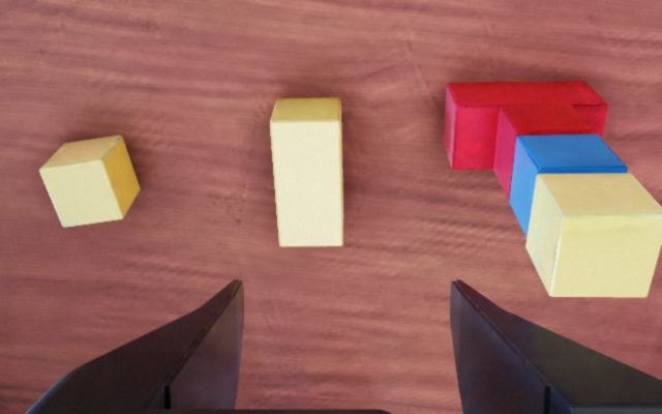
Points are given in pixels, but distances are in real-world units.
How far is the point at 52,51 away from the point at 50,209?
8.1 cm

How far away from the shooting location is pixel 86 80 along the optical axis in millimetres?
296

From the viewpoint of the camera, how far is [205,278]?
1.134 ft

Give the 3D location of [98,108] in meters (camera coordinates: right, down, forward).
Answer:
(-0.106, -0.045, 0.302)

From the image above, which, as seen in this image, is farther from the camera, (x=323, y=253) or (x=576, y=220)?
(x=323, y=253)

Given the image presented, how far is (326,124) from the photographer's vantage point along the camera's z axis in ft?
0.90

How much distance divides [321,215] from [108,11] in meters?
0.13

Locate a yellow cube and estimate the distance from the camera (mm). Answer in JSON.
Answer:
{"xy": [94, 170], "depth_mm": 284}

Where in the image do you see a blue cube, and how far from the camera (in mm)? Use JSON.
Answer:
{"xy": [587, 150], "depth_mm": 226}

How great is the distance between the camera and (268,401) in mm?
385

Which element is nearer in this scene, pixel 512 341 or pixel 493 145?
pixel 512 341

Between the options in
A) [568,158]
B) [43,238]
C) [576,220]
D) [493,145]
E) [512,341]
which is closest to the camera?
[512,341]

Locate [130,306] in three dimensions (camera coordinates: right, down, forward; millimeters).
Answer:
(-107, 53, 355)

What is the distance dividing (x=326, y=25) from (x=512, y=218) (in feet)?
0.43

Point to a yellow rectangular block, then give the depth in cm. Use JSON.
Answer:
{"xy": [303, 156], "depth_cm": 28.0}

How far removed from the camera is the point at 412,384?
37.7 cm

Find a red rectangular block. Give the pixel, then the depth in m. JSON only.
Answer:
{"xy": [461, 114], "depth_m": 0.269}

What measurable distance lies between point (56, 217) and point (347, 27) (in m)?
0.17

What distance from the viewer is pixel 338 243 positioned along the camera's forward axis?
30.0cm

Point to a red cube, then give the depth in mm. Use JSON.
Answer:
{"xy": [509, 121], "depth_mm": 252}

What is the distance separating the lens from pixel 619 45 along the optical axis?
28.4cm

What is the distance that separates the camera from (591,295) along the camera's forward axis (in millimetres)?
202
